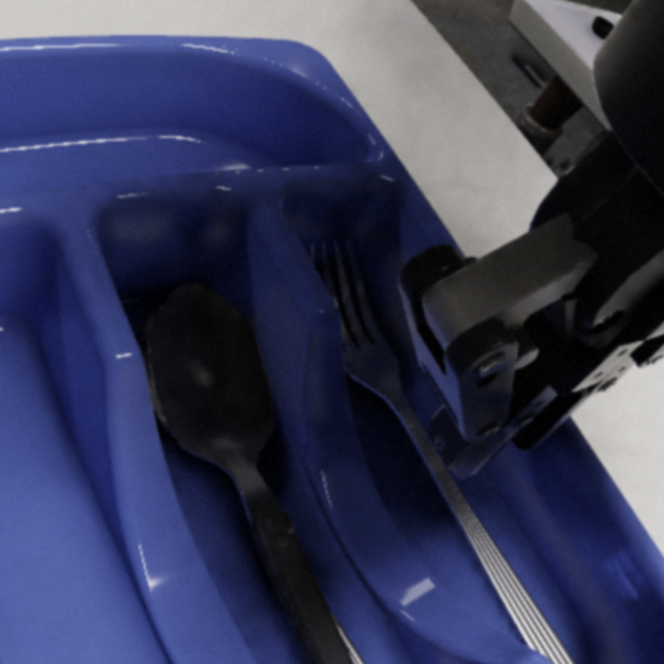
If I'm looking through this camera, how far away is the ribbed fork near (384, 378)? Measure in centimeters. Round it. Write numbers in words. twenty-nine centimetres
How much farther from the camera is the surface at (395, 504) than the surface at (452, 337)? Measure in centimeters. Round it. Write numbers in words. twelve centimetres
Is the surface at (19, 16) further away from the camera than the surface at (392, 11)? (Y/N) N
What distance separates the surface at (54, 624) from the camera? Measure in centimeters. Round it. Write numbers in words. twenty centimetres
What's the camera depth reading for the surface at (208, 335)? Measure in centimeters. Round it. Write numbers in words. twenty-six centimetres
